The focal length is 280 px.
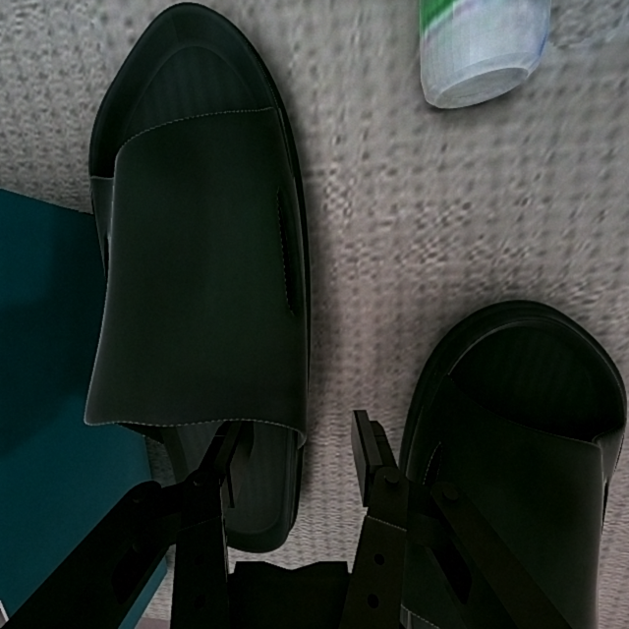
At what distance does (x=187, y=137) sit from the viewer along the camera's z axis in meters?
0.098

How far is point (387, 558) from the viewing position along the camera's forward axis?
72 millimetres

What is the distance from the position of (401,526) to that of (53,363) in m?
0.166

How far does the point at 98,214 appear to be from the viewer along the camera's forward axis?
0.135 metres

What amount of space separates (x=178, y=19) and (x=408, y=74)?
100 mm

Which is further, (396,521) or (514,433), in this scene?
(514,433)

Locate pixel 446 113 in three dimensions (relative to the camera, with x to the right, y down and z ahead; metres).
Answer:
(0.062, -0.095, 0.131)

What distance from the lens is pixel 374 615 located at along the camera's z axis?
6.1cm

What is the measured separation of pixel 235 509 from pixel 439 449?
149 millimetres

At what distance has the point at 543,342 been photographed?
144 millimetres

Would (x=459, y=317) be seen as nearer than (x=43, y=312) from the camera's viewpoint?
No

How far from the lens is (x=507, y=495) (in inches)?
4.82

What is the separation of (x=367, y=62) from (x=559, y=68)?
8.4cm

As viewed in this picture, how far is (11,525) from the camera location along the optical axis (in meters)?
0.118

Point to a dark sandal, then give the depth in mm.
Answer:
(166, 345), 101 mm

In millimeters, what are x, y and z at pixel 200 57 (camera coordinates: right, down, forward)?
(-49, -112, 120)

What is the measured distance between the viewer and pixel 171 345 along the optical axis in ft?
0.331
